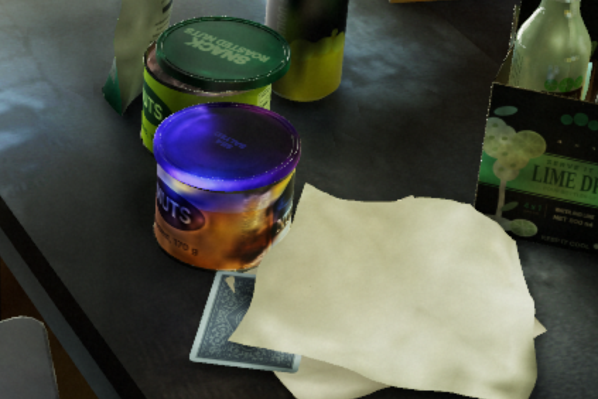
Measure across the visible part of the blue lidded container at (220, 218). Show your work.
Physical size ≈ 8.3 cm
Edges: (155, 217), (291, 221)
Apparent size = √((291 - 155)² + (221 - 217)²) = 136 px
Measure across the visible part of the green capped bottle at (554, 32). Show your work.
Physical size ≈ 4.4 cm
Edges: (521, 26), (590, 39)
Apparent size = √((590 - 521)² + (39 - 26)²) = 70 px
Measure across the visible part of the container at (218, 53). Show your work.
Physical size ≈ 8.9 cm
Edges: (155, 53), (290, 53)
Apparent size = 290 - 155 = 135 px
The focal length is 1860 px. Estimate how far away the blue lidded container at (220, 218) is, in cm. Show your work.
Distance = focal length × physical size / apparent size = 1860 × 8.3 / 136 = 113.5 cm
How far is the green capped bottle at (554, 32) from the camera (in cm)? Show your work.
Distance = focal length × physical size / apparent size = 1860 × 4.4 / 70 = 116.9 cm
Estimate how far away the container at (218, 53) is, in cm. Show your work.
Distance = focal length × physical size / apparent size = 1860 × 8.9 / 135 = 122.6 cm
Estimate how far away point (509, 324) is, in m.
1.12
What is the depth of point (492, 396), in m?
1.05
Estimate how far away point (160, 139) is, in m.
1.13
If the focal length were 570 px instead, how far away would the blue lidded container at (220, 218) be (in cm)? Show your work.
Distance = focal length × physical size / apparent size = 570 × 8.3 / 136 = 34.8 cm
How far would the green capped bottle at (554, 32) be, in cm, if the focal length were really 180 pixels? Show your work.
Distance = focal length × physical size / apparent size = 180 × 4.4 / 70 = 11.3 cm
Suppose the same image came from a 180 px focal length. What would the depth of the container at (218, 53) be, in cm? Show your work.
Distance = focal length × physical size / apparent size = 180 × 8.9 / 135 = 11.9 cm
